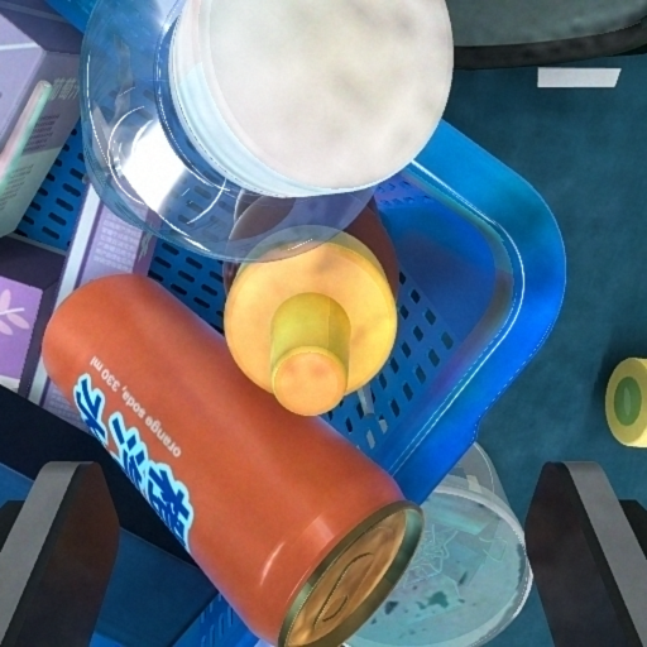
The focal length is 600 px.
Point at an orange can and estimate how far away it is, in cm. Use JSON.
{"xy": [241, 518], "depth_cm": 15.3}
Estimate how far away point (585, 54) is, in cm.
18.8
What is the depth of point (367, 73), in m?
0.071
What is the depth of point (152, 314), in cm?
20.9
